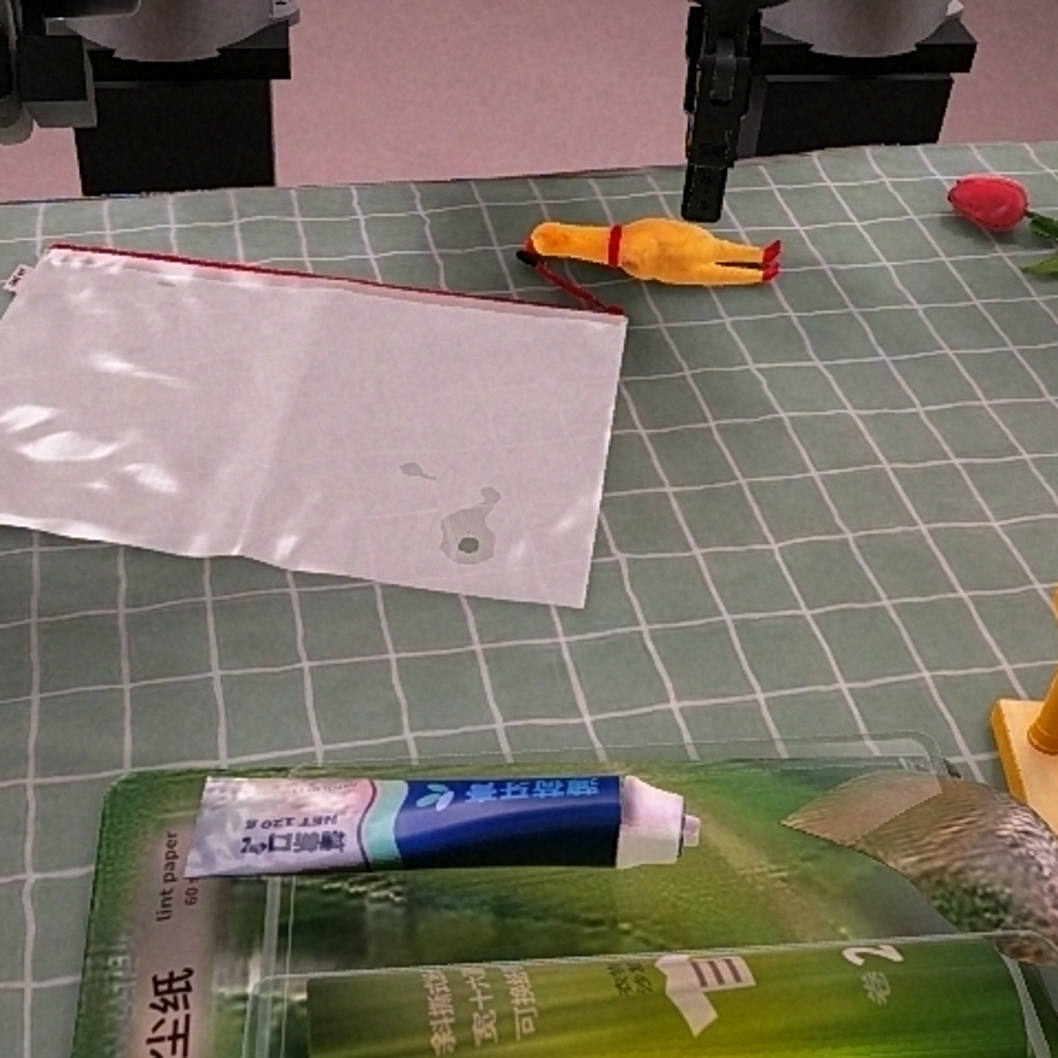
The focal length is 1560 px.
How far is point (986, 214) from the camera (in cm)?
96.7
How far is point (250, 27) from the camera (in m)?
1.11
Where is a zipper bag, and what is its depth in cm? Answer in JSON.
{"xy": [351, 448], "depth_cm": 79.2}
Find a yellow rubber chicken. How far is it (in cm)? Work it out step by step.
Position in the image: (633, 243)
Endpoints: (649, 279), (658, 218)
Apparent size = √((658 - 649)² + (279 - 218)²) = 62 px
Physical size ≈ 3.6 cm
Distance = focal length × physical size / apparent size = 1560 × 3.6 / 62 = 90.6 cm
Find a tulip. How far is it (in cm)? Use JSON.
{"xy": [995, 203], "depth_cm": 96.1}
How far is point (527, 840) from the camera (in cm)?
54.4
